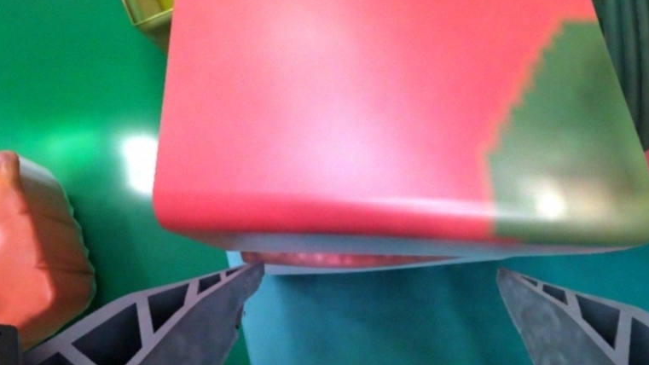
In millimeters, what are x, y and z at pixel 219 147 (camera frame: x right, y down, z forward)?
(-27, -9, 108)

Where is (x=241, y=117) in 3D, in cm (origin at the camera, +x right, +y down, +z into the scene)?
(-2.2, -1.7, 11.0)

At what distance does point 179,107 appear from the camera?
4.46 inches

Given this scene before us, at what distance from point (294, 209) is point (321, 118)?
2.5cm

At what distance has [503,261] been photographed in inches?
8.70

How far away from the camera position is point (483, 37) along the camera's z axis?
10.7cm

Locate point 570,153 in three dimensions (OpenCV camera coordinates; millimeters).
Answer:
(62, -7, 95)

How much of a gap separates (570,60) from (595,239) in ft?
0.158

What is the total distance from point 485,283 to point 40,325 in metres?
0.917

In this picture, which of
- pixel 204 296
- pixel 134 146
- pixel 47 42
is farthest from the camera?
pixel 47 42

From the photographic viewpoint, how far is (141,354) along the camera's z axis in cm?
6.9

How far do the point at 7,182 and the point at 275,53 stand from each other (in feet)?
3.204

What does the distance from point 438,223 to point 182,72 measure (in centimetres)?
8.1

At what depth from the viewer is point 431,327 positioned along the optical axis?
0.709 feet

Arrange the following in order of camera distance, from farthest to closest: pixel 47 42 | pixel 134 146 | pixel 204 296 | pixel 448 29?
1. pixel 47 42
2. pixel 134 146
3. pixel 448 29
4. pixel 204 296

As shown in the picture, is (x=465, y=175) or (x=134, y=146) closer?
(x=465, y=175)

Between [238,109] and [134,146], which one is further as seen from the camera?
[134,146]

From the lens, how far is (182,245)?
1021 mm

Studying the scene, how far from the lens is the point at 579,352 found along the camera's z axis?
70mm

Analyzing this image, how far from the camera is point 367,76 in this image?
107mm

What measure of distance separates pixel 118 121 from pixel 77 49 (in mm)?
283

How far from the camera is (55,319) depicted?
0.863 m

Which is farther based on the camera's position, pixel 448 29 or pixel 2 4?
pixel 2 4
